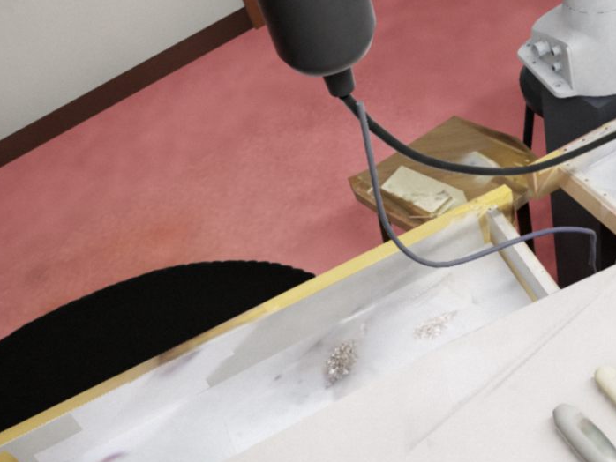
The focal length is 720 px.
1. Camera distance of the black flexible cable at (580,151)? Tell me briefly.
963mm.
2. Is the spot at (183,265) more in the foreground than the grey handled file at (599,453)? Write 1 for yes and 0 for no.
0
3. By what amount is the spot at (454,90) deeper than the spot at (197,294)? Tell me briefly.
Approximately 852mm.
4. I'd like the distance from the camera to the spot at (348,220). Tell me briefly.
About 2179mm.
